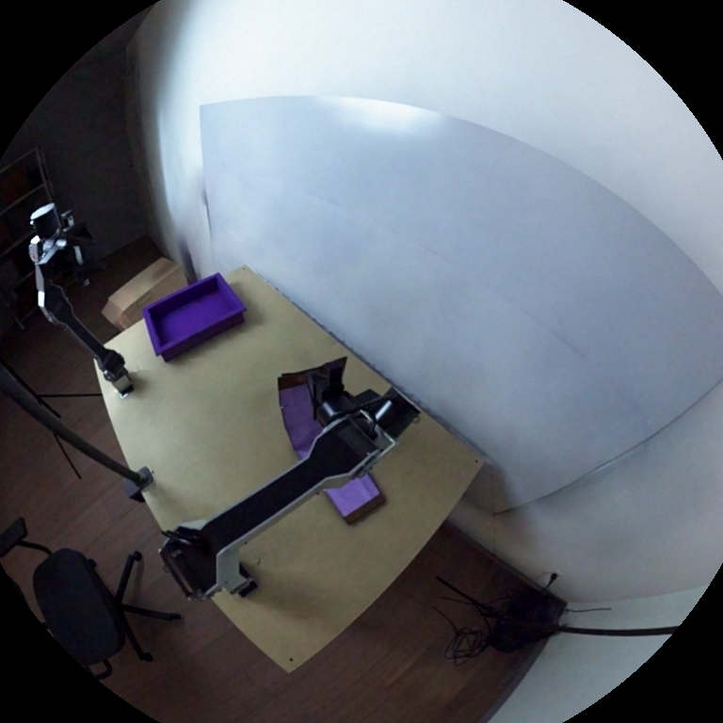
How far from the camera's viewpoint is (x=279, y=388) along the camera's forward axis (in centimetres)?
51.8

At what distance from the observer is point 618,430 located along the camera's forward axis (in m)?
0.433

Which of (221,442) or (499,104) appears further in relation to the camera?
(221,442)

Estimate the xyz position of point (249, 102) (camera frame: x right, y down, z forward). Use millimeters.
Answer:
(-349, -812, 580)

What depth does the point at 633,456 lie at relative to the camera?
0.423 m

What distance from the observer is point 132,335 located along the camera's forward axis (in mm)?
837

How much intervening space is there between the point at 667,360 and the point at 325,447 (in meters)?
0.599

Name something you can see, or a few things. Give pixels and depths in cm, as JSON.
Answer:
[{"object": "tub", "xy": [211, 297], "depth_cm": 99.8}]

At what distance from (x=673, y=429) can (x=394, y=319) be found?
75.2cm

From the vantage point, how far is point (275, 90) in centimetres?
51.2

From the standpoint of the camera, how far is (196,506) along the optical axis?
56.2cm

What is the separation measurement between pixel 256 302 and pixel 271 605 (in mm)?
975

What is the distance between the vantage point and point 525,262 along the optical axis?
432 mm

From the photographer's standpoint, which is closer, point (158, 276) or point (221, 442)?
point (221, 442)

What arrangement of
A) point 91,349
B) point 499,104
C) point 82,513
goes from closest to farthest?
point 499,104 < point 91,349 < point 82,513

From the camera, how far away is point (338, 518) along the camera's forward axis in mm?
610

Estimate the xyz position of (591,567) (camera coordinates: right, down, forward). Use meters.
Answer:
(0.946, 0.845, 0.674)

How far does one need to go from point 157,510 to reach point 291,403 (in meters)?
0.480
